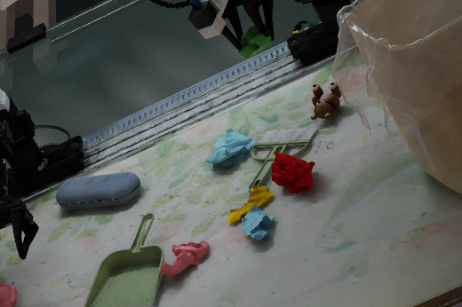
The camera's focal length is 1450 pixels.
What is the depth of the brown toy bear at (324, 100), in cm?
243.4
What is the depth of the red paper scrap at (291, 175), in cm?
222.0
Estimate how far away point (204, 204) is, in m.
2.293
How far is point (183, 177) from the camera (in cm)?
239.4
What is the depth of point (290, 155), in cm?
220.8
